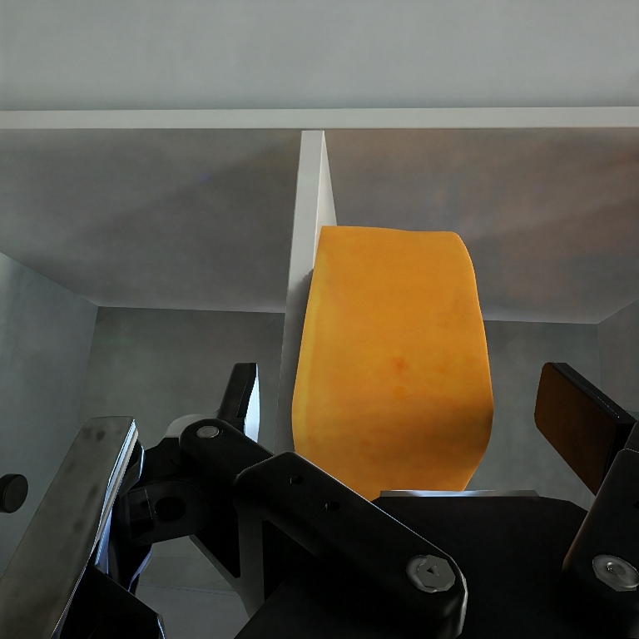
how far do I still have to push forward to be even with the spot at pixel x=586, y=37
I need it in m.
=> roughly 0.065 m
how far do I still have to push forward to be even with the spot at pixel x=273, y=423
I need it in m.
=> roughly 0.243 m
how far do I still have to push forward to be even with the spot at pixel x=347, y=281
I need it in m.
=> roughly 0.022 m
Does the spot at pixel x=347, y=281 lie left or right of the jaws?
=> left
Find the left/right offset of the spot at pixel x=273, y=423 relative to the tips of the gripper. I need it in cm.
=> left 5.8 cm
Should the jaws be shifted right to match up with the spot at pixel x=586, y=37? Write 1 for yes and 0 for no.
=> 1
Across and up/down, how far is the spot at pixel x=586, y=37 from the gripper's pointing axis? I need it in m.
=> right 0.080 m, up 0.109 m
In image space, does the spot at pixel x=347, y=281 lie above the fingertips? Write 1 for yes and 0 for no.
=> 1
